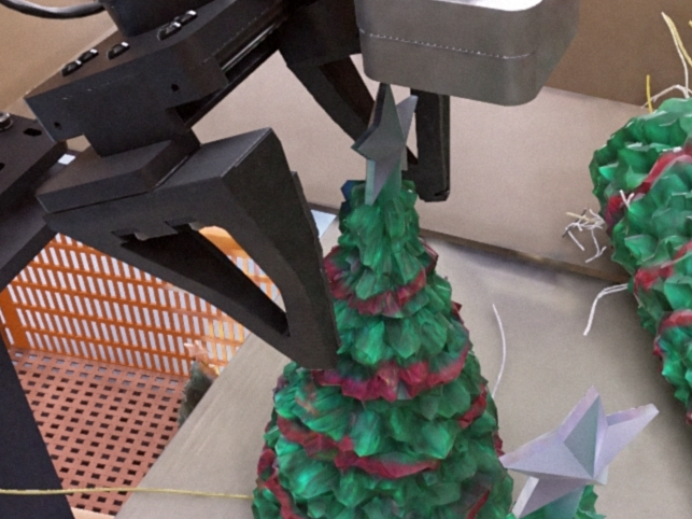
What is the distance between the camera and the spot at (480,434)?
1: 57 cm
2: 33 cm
2
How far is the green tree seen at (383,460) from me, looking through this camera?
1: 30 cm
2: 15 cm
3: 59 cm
1
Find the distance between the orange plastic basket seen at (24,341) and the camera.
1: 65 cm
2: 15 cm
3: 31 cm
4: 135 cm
4
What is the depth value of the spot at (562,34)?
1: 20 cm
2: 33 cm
1
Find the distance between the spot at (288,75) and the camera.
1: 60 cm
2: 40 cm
1
